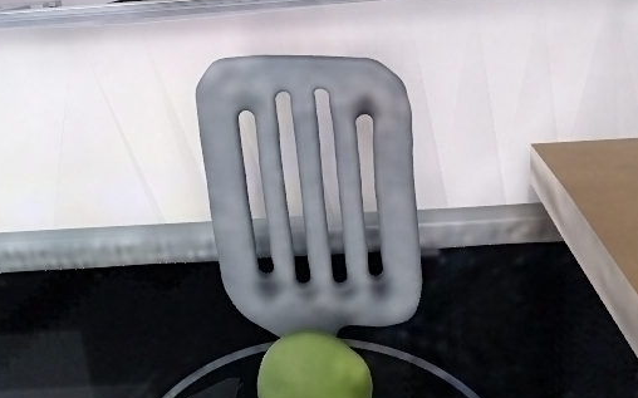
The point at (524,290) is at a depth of 177 millimeters.
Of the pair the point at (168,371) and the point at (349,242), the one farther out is the point at (168,371).
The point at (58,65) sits 173 millimeters from the camera.
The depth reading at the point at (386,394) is 189 millimeters.
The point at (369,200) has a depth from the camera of 177 millimeters.
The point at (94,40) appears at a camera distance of 171 millimeters.
